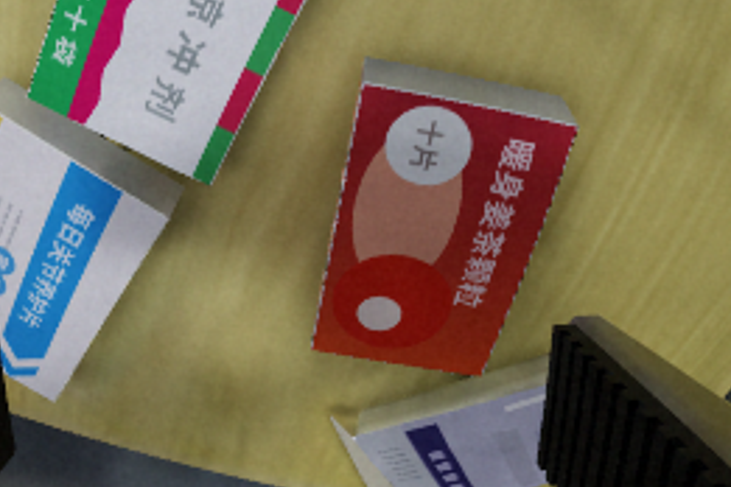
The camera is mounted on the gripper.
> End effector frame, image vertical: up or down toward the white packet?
Down.
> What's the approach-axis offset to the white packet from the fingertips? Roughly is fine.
Approx. 16 cm.
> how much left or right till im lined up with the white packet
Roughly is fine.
8 cm right.
